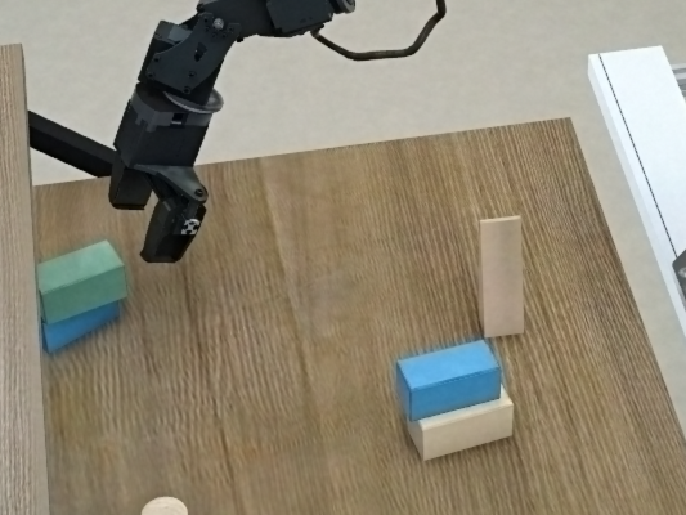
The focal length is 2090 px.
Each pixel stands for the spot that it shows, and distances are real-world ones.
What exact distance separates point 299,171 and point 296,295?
5.26 inches

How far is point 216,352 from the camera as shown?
1.435 m

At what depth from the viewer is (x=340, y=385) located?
140.7 centimetres

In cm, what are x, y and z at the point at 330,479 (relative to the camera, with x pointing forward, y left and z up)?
(134.7, 0.8, -14.3)

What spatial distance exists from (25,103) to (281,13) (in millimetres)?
253

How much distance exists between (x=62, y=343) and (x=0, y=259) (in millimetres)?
141

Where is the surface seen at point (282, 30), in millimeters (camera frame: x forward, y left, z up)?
(1264, 37, 137)

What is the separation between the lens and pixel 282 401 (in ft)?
4.590

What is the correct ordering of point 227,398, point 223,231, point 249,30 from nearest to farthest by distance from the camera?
point 249,30 → point 227,398 → point 223,231

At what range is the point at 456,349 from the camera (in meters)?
1.345

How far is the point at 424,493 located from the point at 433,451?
31 millimetres

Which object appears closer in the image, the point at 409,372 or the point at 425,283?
the point at 409,372

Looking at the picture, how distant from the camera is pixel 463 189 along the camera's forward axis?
5.078ft

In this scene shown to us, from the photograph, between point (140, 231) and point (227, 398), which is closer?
point (227, 398)

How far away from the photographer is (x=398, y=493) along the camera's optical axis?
1.336 m

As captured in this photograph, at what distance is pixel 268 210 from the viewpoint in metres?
1.540

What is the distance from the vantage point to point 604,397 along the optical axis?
1390mm
